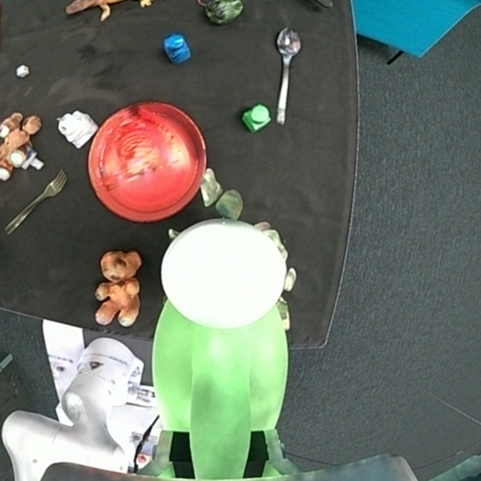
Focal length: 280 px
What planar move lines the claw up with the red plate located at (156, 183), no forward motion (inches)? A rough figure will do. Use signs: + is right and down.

[-4, -4]

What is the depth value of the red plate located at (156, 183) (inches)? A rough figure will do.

18

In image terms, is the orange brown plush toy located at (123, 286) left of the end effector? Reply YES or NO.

YES

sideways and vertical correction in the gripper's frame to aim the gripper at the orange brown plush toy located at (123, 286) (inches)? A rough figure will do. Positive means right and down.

[-6, 3]

